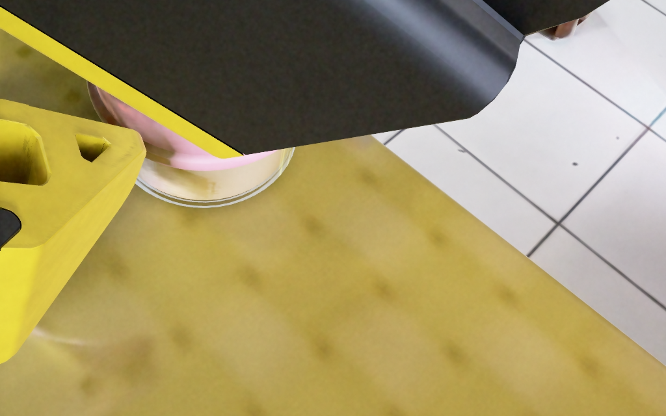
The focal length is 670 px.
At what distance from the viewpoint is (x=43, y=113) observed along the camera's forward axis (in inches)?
3.87

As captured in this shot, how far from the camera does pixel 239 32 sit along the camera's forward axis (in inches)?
2.50

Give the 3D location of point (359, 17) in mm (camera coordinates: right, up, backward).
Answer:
(2, 16, -58)

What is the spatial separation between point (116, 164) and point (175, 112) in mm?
28

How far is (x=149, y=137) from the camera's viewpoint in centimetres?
14.8

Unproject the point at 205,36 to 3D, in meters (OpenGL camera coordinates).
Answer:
(-0.013, 0.017, -0.066)

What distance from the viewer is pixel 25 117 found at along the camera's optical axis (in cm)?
9.5

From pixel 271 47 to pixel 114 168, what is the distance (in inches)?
1.91

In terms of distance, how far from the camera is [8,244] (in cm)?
8.0

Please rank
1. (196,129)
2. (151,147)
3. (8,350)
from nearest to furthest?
(196,129) < (8,350) < (151,147)

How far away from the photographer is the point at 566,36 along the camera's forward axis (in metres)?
1.305

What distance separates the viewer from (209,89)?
0.240ft

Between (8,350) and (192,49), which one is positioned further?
(8,350)

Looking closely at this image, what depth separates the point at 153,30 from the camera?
0.067 metres

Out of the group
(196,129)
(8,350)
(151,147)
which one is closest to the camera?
(196,129)

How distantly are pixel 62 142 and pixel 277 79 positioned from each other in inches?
1.77

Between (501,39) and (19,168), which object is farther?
(19,168)

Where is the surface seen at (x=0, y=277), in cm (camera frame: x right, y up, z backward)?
(-4.2, -0.9, -8.4)

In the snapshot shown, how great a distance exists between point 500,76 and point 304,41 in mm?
18

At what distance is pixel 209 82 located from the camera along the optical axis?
0.236ft

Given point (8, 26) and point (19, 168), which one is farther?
point (19, 168)

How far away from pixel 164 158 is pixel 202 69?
83 millimetres
